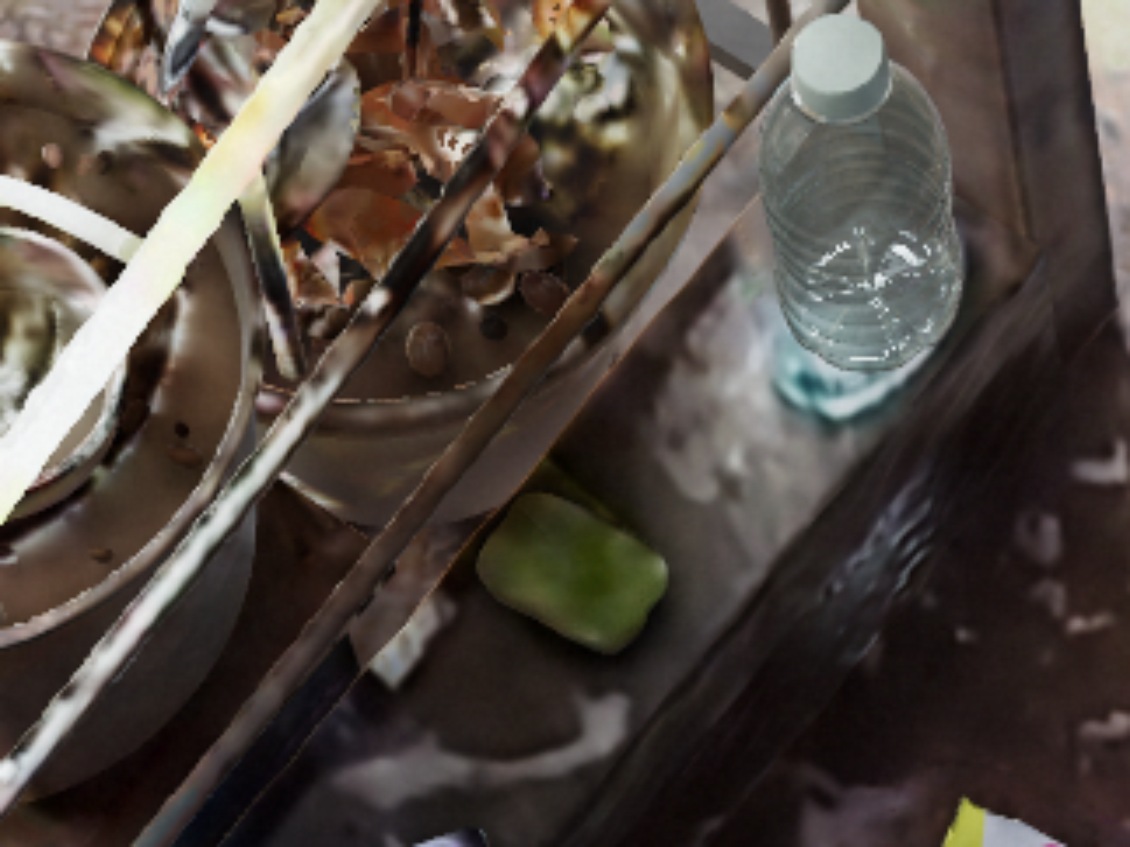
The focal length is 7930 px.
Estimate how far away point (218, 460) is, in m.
2.34
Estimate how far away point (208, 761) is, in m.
2.42
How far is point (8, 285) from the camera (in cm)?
237.6
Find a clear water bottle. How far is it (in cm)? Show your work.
Pixel: (869, 204)
Opposite edges: (769, 229), (951, 209)
Apparent size = √((951 - 769)² + (229 - 209)²) = 183 px
True size ≈ 5.8 cm
Depth = focal length × true size / apparent size = 7930 × 5.8 / 183 = 251.3 cm
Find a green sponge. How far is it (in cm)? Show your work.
Pixel: (533, 568)
Opposite edges: (496, 530), (649, 611)
Apparent size = √((649 - 496)² + (611 - 530)²) = 173 px
True size ≈ 5.8 cm
Depth = focal length × true size / apparent size = 7930 × 5.8 / 173 = 265.9 cm
